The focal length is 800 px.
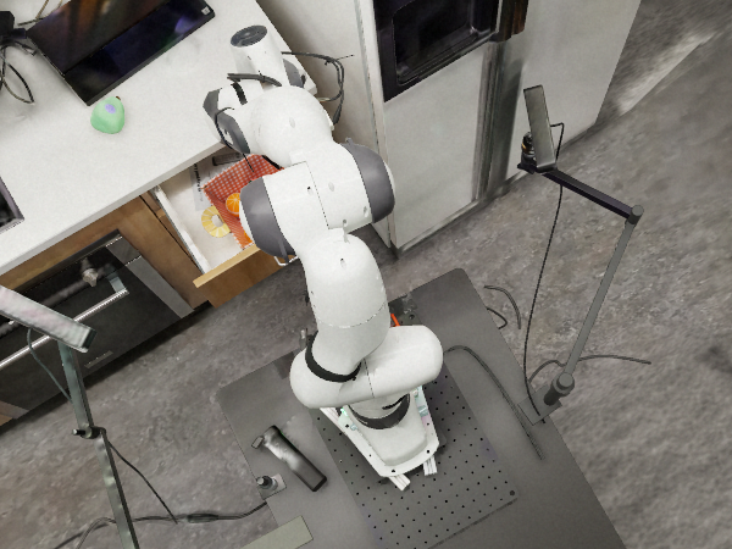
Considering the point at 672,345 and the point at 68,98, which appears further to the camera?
the point at 672,345

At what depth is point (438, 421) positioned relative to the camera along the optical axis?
165.5cm

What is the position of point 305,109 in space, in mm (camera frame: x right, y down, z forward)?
(-81, -225, 1130)

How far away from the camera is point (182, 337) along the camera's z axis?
2.576 metres

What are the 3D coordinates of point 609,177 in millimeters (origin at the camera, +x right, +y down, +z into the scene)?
(816, -324, 2654)

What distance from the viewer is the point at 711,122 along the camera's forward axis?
2694 millimetres

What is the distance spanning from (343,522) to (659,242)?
59.79 inches

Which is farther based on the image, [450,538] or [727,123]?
[727,123]

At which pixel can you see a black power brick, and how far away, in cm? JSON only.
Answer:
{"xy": [1, 22], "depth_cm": 189.9}

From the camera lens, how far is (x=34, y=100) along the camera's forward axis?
185.6 centimetres

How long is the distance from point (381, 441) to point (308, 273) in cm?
53.8

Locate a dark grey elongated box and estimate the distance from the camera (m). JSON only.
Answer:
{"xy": [293, 453], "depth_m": 1.634}

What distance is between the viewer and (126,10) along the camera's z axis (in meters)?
1.813

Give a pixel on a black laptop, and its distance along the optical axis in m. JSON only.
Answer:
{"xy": [120, 28], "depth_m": 1.778}

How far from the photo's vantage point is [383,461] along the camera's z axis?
1.563 metres

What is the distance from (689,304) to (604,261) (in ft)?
0.994

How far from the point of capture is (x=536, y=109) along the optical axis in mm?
1523

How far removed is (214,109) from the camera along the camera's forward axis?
139.4 cm

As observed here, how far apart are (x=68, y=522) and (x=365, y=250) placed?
69.08 inches

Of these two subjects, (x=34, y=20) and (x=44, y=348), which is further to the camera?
(x=44, y=348)
